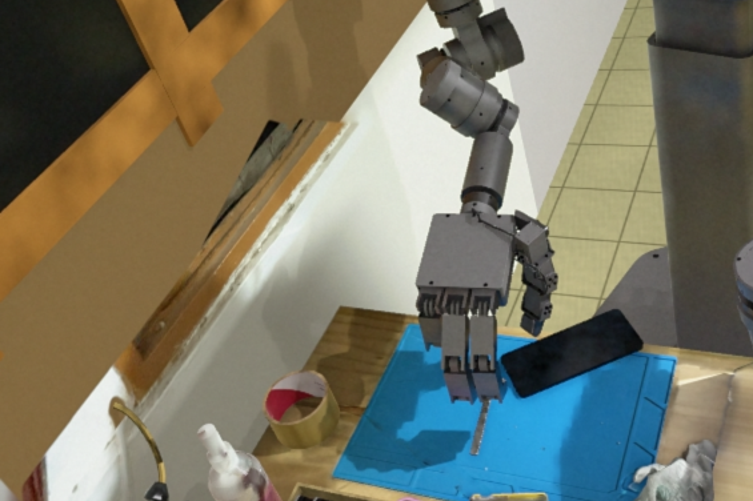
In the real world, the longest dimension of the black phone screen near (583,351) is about 6.4 in.
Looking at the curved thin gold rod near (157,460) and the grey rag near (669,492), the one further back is the curved thin gold rod.
